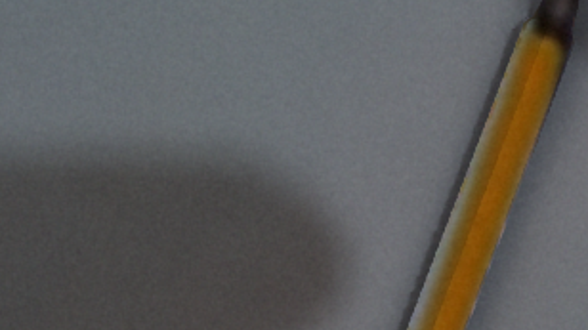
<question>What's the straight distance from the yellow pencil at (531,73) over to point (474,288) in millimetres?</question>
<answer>42</answer>
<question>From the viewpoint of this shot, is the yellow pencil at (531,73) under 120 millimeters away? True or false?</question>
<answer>false</answer>
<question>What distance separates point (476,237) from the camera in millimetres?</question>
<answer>269</answer>
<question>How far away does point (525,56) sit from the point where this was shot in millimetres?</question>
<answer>272</answer>
